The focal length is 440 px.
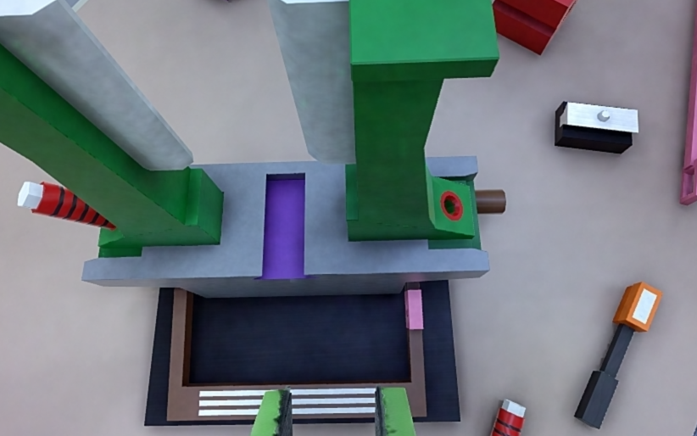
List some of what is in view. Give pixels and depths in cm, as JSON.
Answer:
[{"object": "bolt", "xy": [505, 418], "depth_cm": 28.3}, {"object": "column", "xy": [396, 33], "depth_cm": 7.3}, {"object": "red notched block", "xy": [538, 5], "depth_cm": 34.5}, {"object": "orange black toy", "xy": [638, 317], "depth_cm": 29.7}]

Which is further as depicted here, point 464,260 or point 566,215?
point 566,215

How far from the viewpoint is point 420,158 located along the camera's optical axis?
0.484 ft

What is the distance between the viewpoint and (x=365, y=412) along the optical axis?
271mm

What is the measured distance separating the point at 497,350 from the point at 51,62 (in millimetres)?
300

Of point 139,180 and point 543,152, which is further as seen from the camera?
point 543,152

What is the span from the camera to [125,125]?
143mm

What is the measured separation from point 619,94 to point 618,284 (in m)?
0.161

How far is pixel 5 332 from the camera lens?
32.7 cm

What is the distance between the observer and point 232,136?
370 mm

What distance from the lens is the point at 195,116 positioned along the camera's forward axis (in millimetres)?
377

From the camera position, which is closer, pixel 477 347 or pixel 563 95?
pixel 477 347

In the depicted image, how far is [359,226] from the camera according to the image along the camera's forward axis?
22.2cm

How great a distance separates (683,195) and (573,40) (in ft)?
0.519

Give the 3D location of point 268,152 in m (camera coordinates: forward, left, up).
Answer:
(0.365, 0.066, 0.054)

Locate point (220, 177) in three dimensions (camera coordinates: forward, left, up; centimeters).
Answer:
(26.0, 7.6, 2.4)

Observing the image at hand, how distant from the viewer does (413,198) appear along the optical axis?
0.184m

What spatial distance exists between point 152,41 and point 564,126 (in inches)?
14.29
